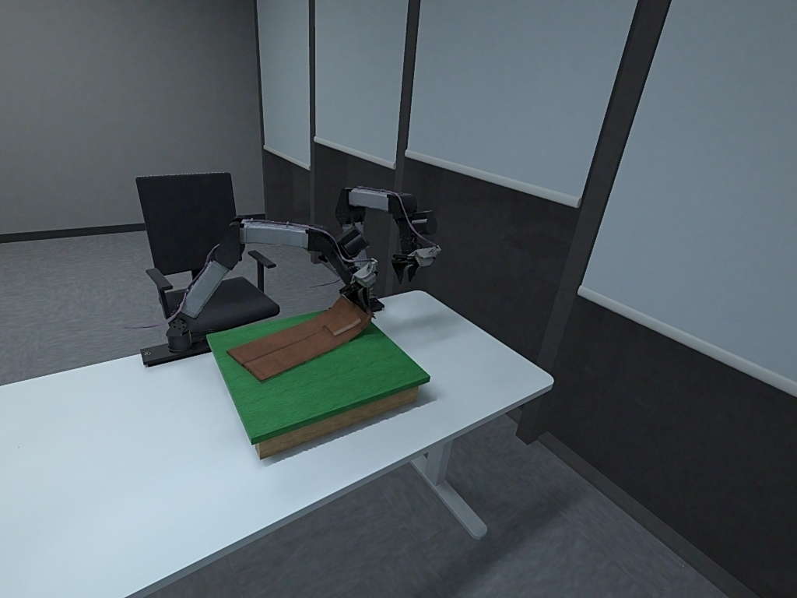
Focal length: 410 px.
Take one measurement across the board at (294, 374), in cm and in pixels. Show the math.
Actual span ≈ 48.2 cm
Edge pixels: (232, 398), (389, 338)
Span in the image = √((389 − 232)² + (398 − 338)²) = 168 px
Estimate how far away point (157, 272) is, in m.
1.942
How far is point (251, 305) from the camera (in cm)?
208.4
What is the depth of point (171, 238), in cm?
205.6
